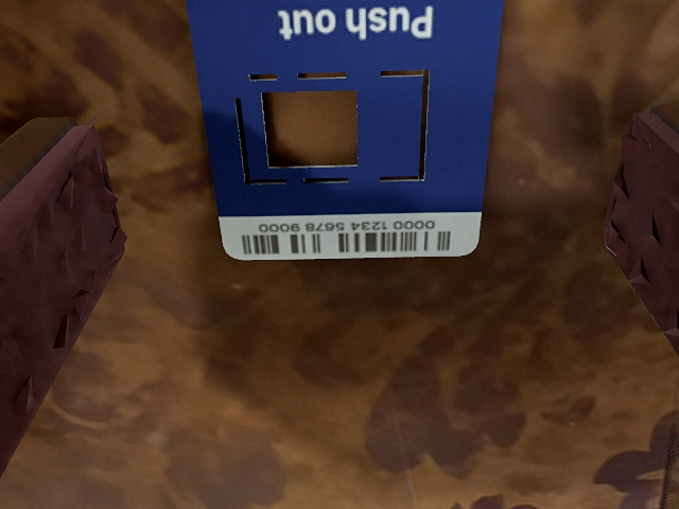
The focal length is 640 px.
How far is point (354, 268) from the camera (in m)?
0.116
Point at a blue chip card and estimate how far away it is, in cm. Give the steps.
Pixel: (436, 200)
Endpoints: (205, 129), (489, 129)
Size in pixels = 489 − 205 = 284 px
Actual size ≈ 4.4 cm
Distance = focal length × actual size ÷ size in pixels = 640 × 4.4 ÷ 284 = 9.9 cm
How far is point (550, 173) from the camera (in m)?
0.105
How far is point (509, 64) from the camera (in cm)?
9.6
